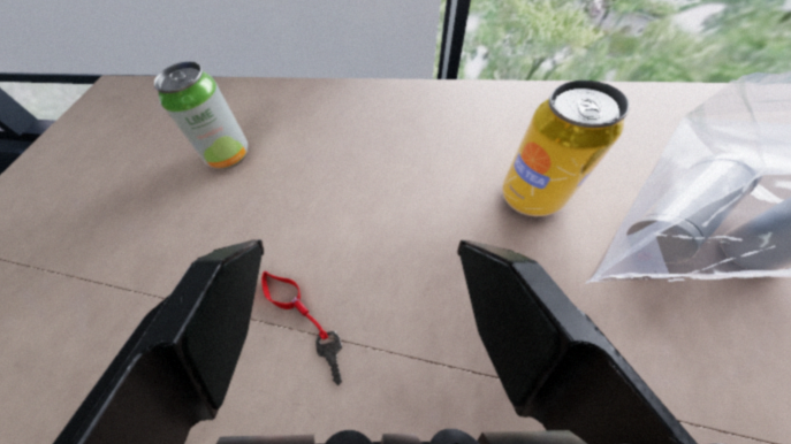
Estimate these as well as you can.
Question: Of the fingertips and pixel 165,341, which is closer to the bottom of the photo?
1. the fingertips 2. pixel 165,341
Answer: 2. pixel 165,341

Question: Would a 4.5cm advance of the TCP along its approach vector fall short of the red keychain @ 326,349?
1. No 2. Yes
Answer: 2. Yes

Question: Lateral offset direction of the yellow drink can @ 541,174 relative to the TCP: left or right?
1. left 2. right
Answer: 2. right

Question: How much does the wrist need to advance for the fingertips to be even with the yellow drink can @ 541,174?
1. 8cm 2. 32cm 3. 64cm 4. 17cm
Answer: 4. 17cm

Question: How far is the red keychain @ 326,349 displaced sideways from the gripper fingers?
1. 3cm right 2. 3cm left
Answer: 2. 3cm left

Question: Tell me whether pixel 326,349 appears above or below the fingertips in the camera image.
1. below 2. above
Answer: 1. below

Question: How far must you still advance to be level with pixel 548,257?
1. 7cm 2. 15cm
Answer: 2. 15cm

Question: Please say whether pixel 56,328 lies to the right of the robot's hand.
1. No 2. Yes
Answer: 1. No

